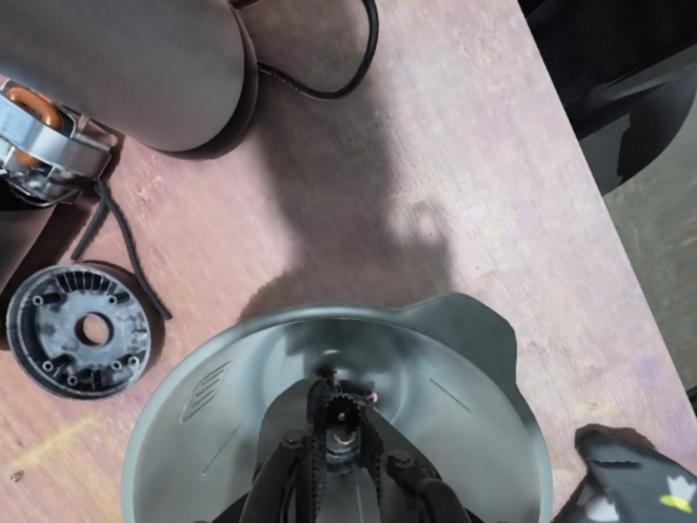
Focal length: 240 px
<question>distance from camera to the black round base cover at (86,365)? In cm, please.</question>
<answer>16.9</answer>
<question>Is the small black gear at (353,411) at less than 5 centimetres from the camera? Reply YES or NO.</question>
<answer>NO</answer>
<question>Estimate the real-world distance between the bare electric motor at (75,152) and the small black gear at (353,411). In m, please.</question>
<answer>0.228</answer>
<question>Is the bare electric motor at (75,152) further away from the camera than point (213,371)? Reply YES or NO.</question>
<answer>YES</answer>
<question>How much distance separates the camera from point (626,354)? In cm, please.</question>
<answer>20.7</answer>
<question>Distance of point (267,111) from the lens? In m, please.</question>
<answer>0.173</answer>
